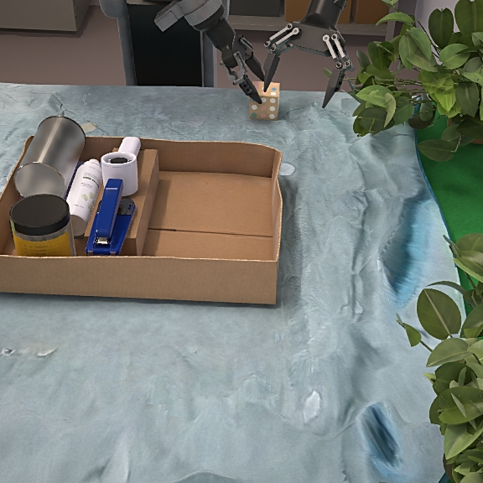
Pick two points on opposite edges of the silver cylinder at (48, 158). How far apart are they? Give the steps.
Real span ≈ 8.0 cm
Edge pixels: (26, 150), (74, 169)
Span in pixels = sqrt((74 - 26)^2 + (169 - 150)^2) = 52 px
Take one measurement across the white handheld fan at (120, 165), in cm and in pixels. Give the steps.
Real span ≈ 5.6 cm
Edge pixels: (101, 164), (137, 167)
Span in pixels = sqrt((137 - 101)^2 + (167 - 164)^2) = 36 px
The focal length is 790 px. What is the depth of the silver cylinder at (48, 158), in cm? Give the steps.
Distance = focal length * real span / span in pixels = 790 * 8.0 / 52 = 121.5 cm
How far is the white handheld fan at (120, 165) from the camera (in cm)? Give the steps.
Distance = focal length * real span / span in pixels = 790 * 5.6 / 36 = 122.9 cm
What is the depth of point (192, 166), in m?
1.443
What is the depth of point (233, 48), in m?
1.518
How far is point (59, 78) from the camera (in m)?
3.192
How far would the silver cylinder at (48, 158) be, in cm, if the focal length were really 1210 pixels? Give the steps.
Distance = focal length * real span / span in pixels = 1210 * 8.0 / 52 = 186.2 cm
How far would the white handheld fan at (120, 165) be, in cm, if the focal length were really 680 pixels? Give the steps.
Distance = focal length * real span / span in pixels = 680 * 5.6 / 36 = 105.8 cm
